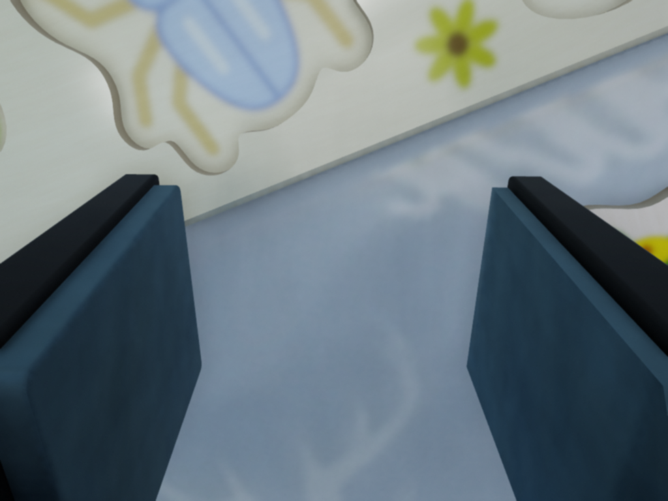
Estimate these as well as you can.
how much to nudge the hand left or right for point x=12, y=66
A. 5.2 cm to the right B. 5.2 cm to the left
B
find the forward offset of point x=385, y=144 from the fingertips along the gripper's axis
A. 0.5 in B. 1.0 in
B
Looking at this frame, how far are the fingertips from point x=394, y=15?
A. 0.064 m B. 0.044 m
B
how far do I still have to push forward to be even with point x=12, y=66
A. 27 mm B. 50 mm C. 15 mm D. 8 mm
A
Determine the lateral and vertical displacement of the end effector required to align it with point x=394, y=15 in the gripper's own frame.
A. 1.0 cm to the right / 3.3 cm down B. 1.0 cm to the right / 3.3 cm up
B
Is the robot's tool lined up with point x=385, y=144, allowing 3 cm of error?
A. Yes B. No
A
